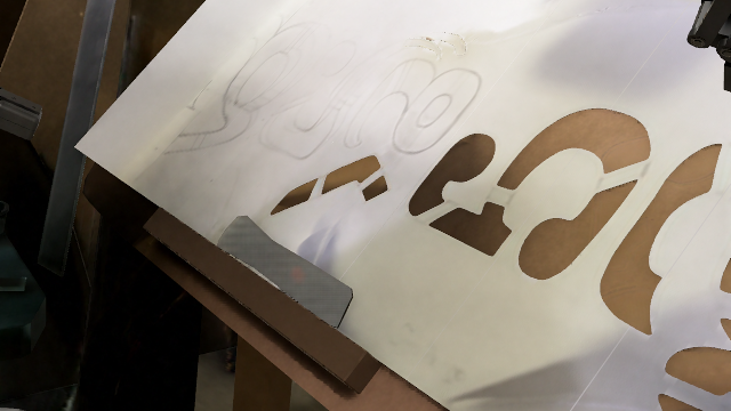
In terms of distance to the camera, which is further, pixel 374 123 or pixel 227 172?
pixel 227 172

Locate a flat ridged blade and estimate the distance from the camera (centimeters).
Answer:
[312, 293], 59.8 centimeters

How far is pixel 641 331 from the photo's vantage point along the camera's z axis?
0.452 meters

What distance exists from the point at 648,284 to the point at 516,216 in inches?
4.01

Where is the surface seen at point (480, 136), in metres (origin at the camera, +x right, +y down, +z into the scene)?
(0.079, -0.048, 0.607)

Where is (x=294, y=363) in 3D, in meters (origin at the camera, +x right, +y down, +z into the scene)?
(-0.047, 0.104, 0.579)

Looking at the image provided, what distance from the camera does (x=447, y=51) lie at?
2.242ft

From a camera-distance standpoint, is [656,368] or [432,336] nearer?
[656,368]

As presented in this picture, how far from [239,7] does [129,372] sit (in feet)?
1.767

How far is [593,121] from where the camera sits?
0.558m

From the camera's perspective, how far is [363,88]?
716 millimetres

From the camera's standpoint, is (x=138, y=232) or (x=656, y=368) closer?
(x=656, y=368)

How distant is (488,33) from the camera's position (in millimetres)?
669

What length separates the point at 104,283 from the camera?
112.9 cm

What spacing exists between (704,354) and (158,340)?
906 mm

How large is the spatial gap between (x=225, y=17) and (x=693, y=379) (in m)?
0.665

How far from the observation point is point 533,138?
22.73 inches

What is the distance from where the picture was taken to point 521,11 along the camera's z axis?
0.662m

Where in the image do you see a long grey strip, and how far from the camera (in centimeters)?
(79, 107), 97.0 centimeters
